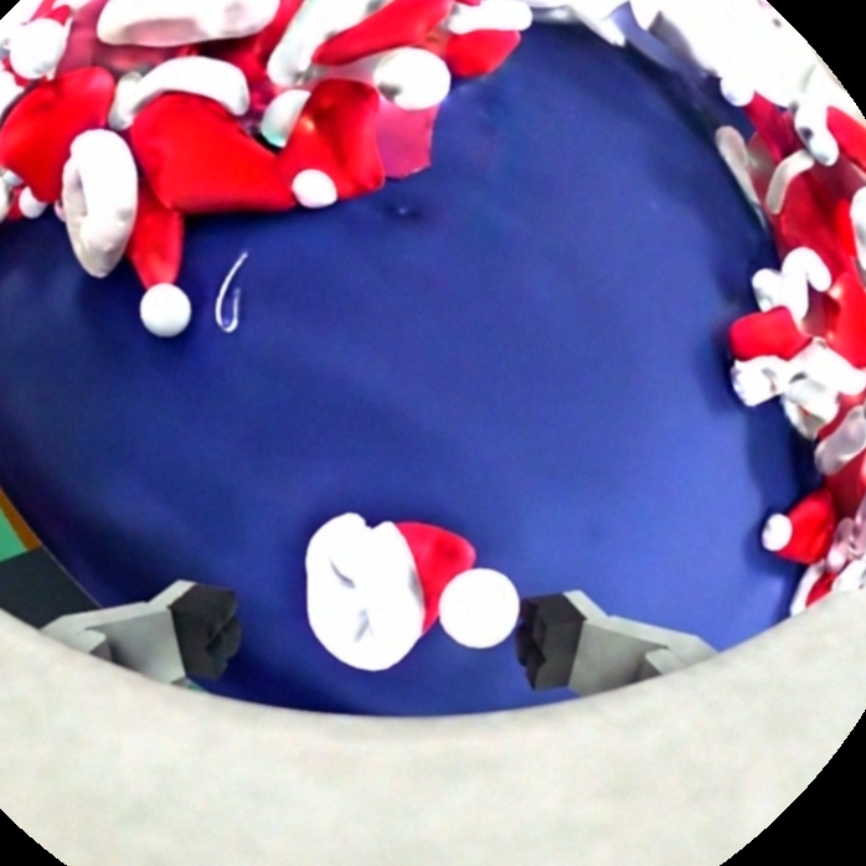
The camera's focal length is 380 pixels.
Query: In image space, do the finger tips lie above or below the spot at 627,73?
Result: The finger tips appear below the spot at 627,73 in the picture.
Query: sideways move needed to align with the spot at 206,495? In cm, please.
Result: About 5.3 cm to the left.
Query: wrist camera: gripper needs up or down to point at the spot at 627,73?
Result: The answer is up.
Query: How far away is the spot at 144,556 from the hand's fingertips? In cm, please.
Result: roughly 8.4 cm
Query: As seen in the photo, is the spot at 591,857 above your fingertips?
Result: No.
